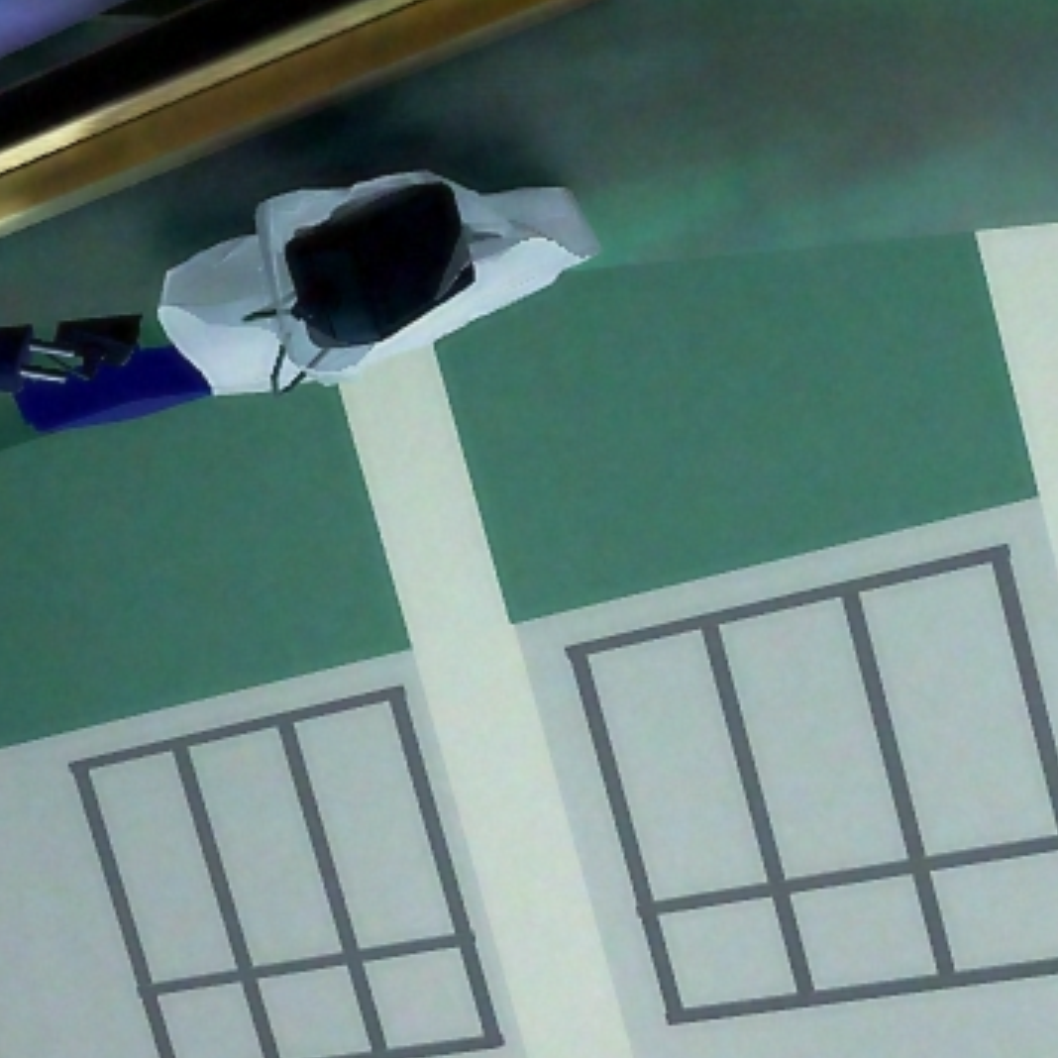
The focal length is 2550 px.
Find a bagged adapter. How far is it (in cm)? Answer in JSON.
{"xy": [340, 268], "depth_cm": 73.0}
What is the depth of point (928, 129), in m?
1.001
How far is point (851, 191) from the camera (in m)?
1.151
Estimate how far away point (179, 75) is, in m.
0.629
